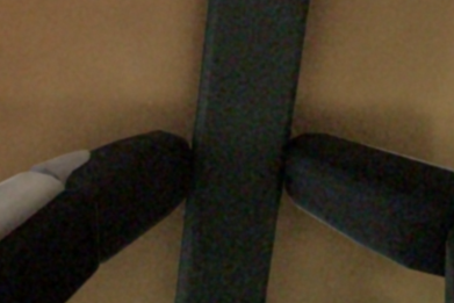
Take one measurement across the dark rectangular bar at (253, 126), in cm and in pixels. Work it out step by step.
Actual size ≈ 2.0 cm
Endpoints: (193, 119), (291, 132)
Size in pixels = √((291 - 193)² + (132 - 119)²) = 99 px
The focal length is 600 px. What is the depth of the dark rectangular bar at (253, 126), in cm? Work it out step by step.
Distance = focal length × actual size / size in pixels = 600 × 2.0 / 99 = 12.1 cm
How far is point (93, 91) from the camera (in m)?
0.145
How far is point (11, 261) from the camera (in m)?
0.082
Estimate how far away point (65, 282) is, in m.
0.094
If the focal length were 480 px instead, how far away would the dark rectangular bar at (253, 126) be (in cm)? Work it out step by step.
Distance = focal length × actual size / size in pixels = 480 × 2.0 / 99 = 9.7 cm
